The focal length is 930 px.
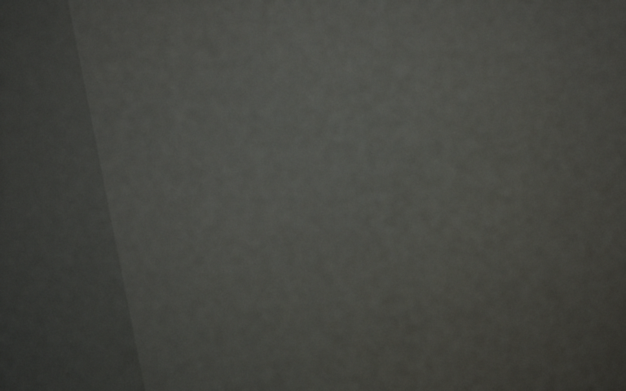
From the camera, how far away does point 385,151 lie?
1.760 meters

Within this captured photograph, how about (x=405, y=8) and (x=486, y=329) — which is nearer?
(x=405, y=8)

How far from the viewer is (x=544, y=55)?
1.620 m

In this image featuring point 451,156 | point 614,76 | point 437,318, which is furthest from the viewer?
point 437,318

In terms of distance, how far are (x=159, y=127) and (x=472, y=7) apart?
666mm

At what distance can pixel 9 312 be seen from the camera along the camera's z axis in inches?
84.62

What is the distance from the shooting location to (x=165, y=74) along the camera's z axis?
1.835 metres

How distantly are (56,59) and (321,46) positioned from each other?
1.839 ft

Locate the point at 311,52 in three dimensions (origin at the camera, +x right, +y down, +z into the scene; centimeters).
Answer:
(-0.2, -26.6, 173.5)

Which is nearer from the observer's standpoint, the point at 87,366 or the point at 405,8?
the point at 405,8

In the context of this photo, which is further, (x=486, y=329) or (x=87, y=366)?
(x=87, y=366)

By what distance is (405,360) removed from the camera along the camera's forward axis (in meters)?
1.900

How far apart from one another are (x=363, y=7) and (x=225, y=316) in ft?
2.379

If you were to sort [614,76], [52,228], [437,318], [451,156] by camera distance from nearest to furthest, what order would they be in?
[614,76], [451,156], [437,318], [52,228]

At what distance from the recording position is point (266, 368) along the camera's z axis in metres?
2.001

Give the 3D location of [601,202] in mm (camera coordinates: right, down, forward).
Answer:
(519, 12, 1678)

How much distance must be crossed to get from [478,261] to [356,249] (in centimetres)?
23.8

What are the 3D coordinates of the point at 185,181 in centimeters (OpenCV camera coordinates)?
(-26.0, -2.9, 190.3)

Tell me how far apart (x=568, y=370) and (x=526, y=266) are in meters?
0.229

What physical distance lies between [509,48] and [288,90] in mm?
420

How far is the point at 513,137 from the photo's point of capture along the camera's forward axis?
1683mm

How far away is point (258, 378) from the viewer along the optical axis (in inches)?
79.35

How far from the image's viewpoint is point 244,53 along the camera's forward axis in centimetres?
177.3
